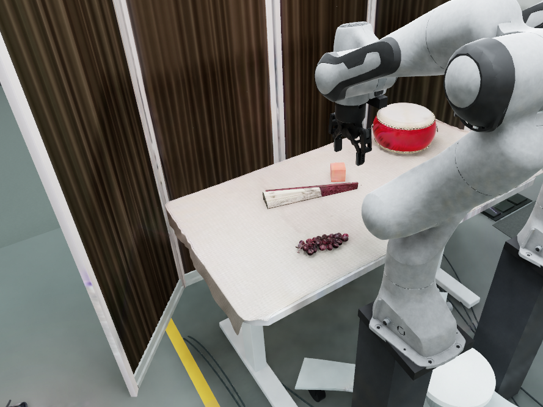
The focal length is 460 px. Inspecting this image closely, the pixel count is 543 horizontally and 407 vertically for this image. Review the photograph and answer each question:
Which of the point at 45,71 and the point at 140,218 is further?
the point at 140,218

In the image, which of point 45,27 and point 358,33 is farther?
point 45,27

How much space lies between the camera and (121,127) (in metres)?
1.506

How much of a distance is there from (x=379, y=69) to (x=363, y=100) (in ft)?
0.893

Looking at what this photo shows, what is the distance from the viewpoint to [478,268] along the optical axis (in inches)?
84.82

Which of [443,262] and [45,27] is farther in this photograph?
[443,262]

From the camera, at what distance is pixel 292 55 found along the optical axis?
6.026 feet

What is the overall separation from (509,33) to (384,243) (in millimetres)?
788

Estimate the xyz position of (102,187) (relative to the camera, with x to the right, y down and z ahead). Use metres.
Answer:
(-0.520, -0.049, 1.415)

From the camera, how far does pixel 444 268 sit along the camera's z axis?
7.106 feet

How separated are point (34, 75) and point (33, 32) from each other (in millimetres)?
99

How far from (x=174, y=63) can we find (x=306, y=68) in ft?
1.866

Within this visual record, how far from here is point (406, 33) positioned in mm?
757

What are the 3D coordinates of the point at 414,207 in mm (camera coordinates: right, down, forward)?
(253, 7, 806)

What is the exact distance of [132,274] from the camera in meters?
1.651

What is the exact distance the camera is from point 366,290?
2.079m

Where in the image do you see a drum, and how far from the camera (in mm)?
[394,130], 1676 mm

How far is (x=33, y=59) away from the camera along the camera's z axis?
1084 millimetres
